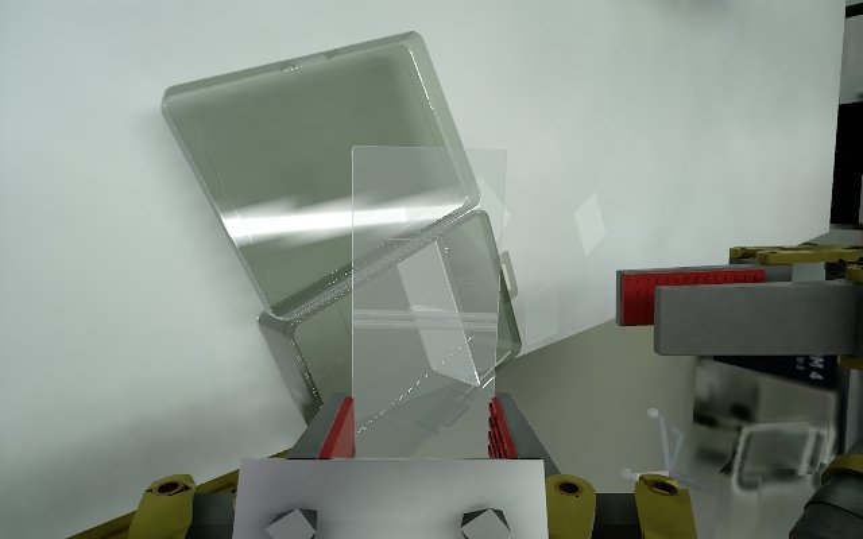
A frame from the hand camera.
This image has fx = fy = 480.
How far should the hand move laterally to line up with the small translucent rectangle near (x=592, y=224)? Answer: 17.6 cm to the right
How much up-down offset separates the small translucent rectangle near (x=592, y=224) from the TCP's approach line in the tool frame? Answer: 5.5 cm up
If we only count the gripper's forward direction, how far is the small translucent rectangle near (x=592, y=224) from the fingertips? Answer: 36.0 cm
